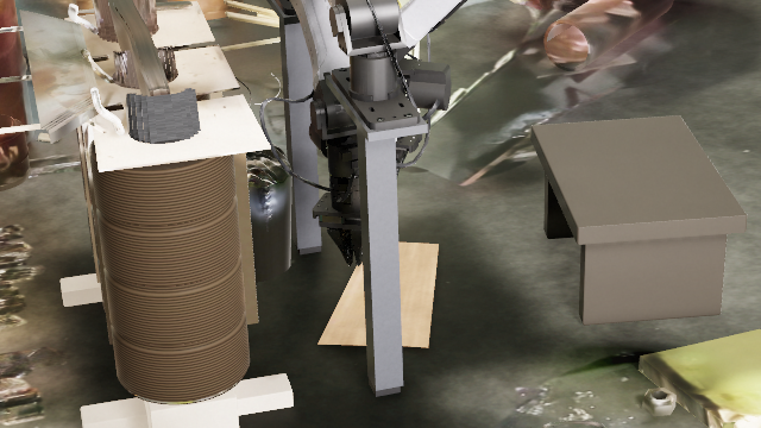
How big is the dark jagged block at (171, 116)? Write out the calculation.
Real span ≈ 9.2 cm
Endpoints: (127, 120), (198, 114)
Span in the image = √((198 - 127)² + (120 - 114)²) = 71 px
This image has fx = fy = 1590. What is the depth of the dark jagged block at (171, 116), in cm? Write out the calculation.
Depth = focal length × real span / span in the image = 1590 × 9.2 / 71 = 206.0 cm
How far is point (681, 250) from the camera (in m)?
2.426
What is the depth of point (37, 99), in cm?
208.0
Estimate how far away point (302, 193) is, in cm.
265.4
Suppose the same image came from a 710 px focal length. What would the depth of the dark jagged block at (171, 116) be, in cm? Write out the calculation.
Depth = focal length × real span / span in the image = 710 × 9.2 / 71 = 92.0 cm
